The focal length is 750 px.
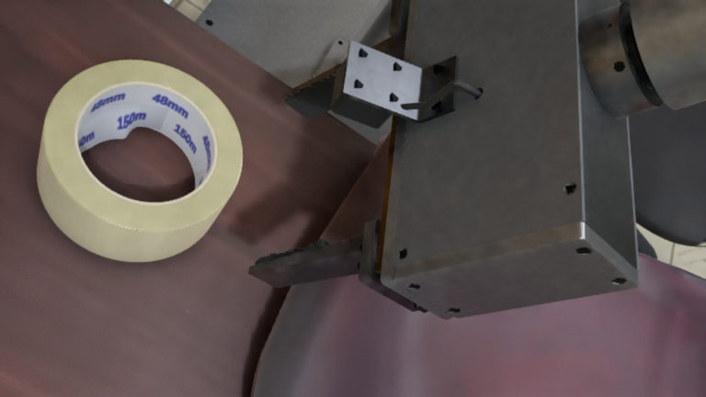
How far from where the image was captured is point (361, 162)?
1.772ft

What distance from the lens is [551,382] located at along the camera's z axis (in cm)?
44.8

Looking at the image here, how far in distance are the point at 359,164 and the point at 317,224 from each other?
0.063 m

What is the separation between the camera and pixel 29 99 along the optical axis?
17.88 inches

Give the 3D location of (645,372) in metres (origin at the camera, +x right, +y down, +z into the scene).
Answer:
(0.185, 0.110, 0.473)

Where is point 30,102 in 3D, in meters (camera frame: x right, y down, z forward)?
(-0.195, -0.058, 0.454)

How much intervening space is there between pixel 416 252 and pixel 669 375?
0.938ft

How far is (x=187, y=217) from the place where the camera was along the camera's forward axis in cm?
41.2

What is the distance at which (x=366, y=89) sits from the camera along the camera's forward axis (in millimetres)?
302

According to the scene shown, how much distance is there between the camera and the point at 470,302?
0.953ft

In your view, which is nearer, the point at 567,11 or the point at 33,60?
the point at 567,11

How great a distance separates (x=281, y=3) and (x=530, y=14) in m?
0.772

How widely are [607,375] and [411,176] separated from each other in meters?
0.243

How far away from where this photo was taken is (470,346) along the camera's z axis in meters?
0.435

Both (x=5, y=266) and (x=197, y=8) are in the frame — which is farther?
(x=197, y=8)

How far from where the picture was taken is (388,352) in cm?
40.7

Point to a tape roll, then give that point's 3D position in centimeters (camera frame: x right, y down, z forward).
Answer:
[121, 225], at (-12.2, 1.4, 39.5)

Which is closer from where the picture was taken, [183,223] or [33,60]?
[183,223]
